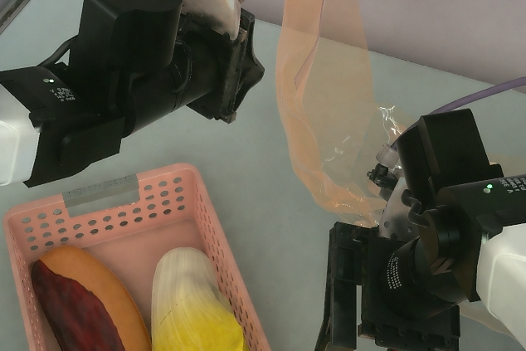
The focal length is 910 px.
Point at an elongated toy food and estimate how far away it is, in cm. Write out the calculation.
Position in the image: (71, 287)
Edges: (49, 324), (126, 288)
Span in pixels = sqrt((126 - 49)^2 + (324 - 288)^2) = 85 px
Physical span ≈ 8.5 cm
Depth = focal length * physical span / span in pixels = 910 * 8.5 / 85 = 91.0 cm
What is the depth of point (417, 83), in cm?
117.4
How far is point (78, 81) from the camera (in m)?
0.684
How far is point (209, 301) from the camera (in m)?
0.858
